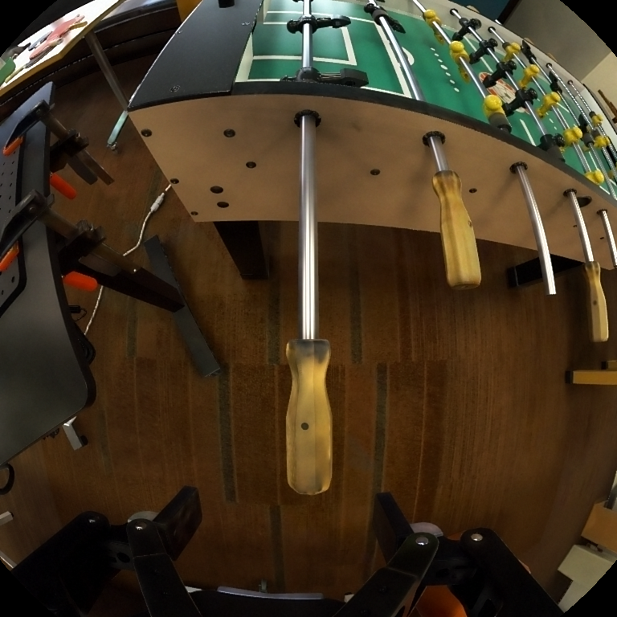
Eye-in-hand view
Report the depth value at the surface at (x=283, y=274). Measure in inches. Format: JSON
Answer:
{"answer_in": 41.3}
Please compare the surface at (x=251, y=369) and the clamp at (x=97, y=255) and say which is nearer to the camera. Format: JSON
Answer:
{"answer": "clamp at (x=97, y=255)"}
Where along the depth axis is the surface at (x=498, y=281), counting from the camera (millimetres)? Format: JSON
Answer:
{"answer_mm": 1148}
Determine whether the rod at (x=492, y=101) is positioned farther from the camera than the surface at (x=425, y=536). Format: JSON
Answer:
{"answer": true}
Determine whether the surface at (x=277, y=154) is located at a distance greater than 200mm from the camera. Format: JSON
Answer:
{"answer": true}
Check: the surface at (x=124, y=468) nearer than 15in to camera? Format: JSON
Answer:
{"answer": false}
